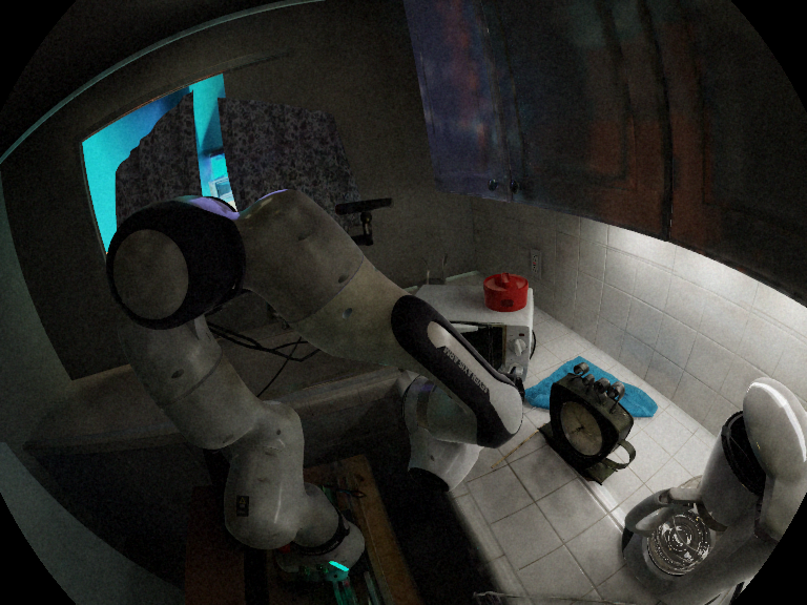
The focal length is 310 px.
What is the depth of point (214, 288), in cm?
20.1
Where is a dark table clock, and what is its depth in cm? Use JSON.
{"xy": [595, 415], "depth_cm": 44.3}
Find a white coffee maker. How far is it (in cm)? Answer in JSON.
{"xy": [634, 554], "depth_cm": 28.0}
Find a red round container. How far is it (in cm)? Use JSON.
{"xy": [494, 287], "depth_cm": 77.3}
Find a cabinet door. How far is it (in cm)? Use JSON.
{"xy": [571, 107], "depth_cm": 37.3}
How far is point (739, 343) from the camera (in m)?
0.36
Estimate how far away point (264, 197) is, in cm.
25.4
